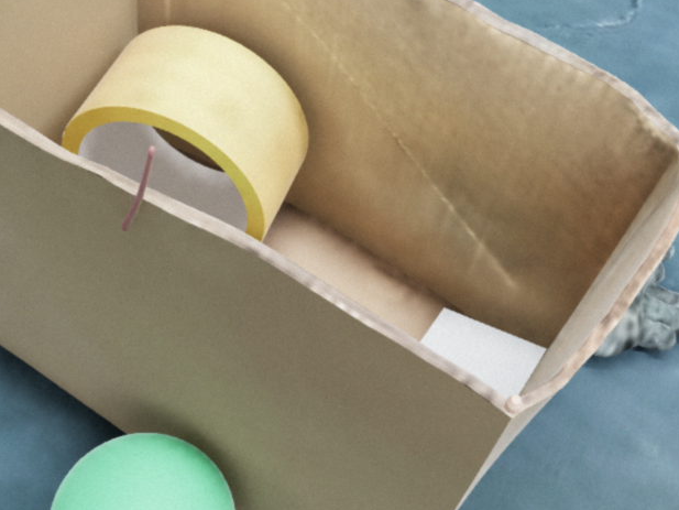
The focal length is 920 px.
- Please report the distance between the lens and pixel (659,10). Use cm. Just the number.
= 58.4
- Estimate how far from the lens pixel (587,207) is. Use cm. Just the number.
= 33.7
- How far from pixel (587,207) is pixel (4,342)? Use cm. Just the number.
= 23.7
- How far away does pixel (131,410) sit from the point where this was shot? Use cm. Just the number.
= 34.9
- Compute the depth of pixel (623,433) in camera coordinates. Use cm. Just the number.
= 40.2
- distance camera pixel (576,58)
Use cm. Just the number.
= 30.3
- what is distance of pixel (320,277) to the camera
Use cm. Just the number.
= 42.2
